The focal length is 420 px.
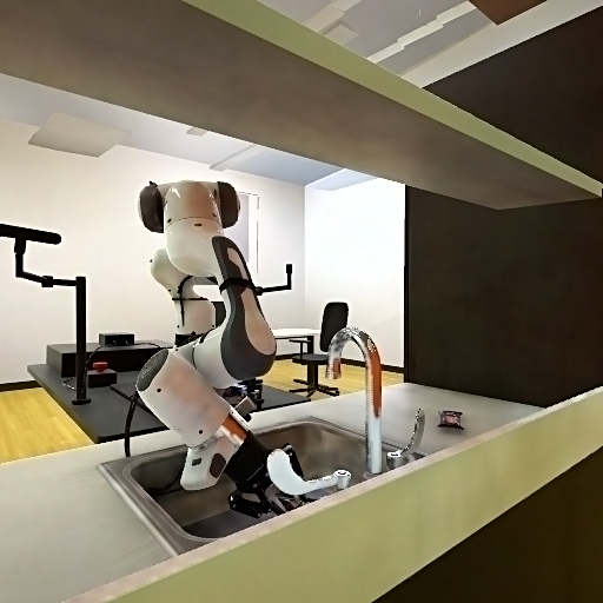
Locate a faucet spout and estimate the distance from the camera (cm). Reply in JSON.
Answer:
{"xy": [373, 357], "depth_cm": 54.2}

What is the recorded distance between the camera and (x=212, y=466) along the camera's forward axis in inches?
23.62

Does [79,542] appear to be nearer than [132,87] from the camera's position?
No

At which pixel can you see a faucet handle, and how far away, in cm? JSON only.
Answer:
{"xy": [285, 479], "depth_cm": 48.2}

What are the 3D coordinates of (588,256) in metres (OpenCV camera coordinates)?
(0.693, -0.109, 1.017)

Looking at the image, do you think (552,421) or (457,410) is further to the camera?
(457,410)

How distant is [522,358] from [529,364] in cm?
2.3

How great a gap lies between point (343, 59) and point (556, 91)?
38.96 inches

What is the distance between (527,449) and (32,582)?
624 millimetres

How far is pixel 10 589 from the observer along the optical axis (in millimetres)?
408

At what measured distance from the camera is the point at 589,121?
3.334 feet

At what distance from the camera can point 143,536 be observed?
499mm

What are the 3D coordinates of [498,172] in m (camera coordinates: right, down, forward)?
(0.308, -0.201, 0.658)

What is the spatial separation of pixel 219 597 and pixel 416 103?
46.9cm

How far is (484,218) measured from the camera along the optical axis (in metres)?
1.22

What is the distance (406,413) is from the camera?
1.03 metres

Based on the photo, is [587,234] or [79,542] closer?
[79,542]

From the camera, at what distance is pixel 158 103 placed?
430 mm

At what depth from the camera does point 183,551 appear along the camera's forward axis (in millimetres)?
463
